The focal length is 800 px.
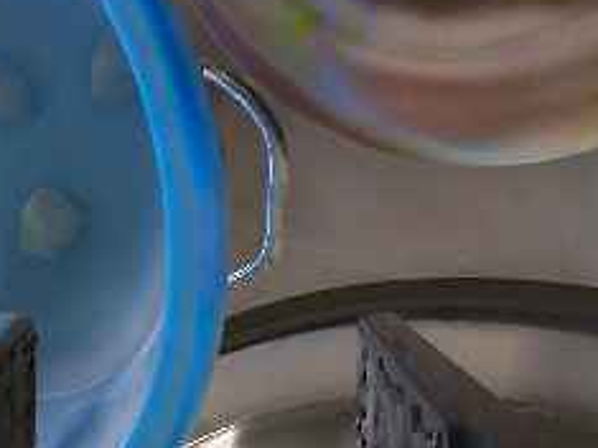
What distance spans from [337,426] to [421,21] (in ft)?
0.670

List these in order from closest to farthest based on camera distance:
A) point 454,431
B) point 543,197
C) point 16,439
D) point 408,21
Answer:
point 454,431 → point 16,439 → point 408,21 → point 543,197

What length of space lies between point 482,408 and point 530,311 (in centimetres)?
25.4

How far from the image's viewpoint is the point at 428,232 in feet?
1.098

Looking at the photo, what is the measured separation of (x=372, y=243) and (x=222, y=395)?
10.7 centimetres

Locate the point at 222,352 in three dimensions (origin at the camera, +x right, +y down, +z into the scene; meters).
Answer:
(-0.037, 0.062, 0.383)

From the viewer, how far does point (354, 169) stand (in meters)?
0.336

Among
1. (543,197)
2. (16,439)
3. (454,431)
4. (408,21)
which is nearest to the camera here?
(454,431)

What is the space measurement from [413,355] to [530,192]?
221 millimetres

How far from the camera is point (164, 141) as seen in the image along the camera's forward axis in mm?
201

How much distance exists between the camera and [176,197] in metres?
0.203

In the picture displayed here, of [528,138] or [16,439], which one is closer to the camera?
[16,439]

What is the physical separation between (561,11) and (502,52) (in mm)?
16

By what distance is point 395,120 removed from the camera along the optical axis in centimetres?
21.6

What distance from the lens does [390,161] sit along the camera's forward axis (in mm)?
330

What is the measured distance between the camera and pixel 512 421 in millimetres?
88

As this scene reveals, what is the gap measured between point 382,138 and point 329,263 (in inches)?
5.07

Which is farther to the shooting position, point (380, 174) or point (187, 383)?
point (380, 174)

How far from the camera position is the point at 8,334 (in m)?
0.120

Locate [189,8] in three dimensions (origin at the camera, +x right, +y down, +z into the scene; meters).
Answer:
(-0.047, -0.092, 0.336)

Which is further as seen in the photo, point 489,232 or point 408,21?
point 489,232

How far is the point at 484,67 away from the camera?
202 millimetres

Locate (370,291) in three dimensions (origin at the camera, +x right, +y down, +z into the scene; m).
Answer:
(0.029, 0.028, 0.338)
